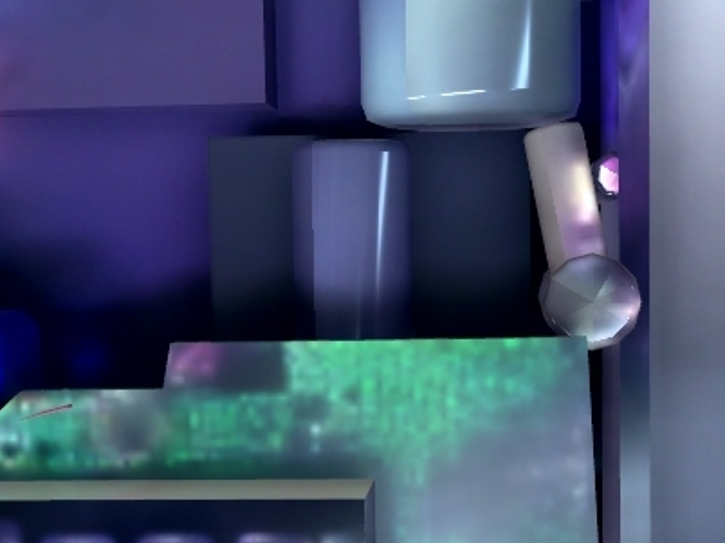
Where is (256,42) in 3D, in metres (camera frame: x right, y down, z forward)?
(-0.014, -0.030, 0.161)

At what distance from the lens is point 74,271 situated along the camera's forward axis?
173 millimetres

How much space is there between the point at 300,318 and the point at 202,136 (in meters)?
0.035

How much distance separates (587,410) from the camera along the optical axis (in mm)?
128

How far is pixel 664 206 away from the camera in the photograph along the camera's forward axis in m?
0.168

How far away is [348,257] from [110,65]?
4.4 cm

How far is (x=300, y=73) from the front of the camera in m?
0.169

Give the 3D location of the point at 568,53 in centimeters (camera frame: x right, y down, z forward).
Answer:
(2.4, -2.6, 14.5)

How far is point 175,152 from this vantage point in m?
0.171

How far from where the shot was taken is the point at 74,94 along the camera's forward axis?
163 millimetres

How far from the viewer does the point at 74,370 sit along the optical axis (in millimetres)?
174

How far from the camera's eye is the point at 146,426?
0.134 m

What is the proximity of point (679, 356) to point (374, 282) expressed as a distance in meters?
0.049

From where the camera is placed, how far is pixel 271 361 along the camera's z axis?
13.2cm

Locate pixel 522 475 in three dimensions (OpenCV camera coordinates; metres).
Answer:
(0.017, 0.022, 0.129)
